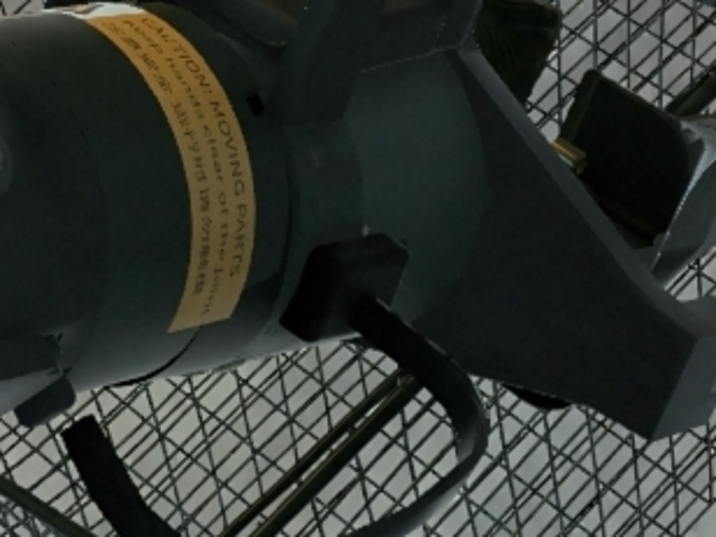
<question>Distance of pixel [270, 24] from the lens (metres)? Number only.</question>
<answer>0.454</answer>
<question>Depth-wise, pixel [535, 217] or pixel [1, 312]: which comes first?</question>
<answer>pixel [1, 312]</answer>
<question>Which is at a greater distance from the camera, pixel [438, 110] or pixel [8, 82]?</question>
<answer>pixel [438, 110]</answer>
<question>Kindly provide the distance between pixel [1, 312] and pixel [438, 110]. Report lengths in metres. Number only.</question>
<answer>0.104</answer>
